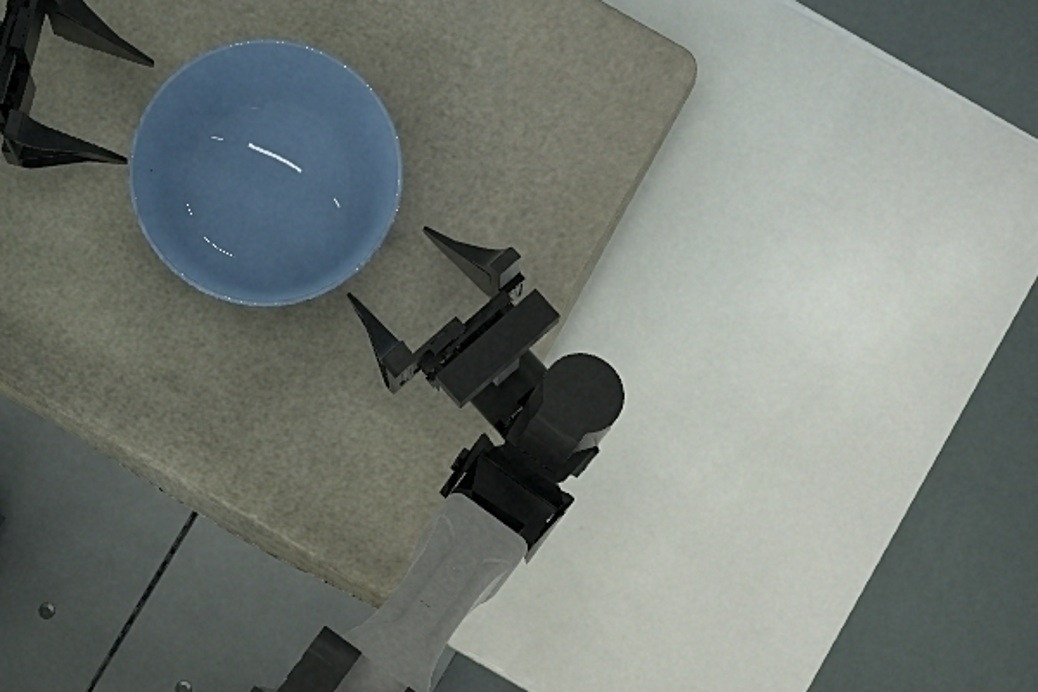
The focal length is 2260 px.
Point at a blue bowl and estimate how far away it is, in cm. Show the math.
Pixel: (218, 172)
Edges: (169, 76), (361, 268)
Span in the image = √((361 - 169)² + (268 - 76)²) = 272 px
Physical span ≈ 20.0 cm
Distance from the camera = focal length · physical span / span in the image = 2260 · 20.0 / 272 = 166.2 cm
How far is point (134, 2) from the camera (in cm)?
175.4
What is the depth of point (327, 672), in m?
1.39
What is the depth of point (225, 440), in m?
1.72
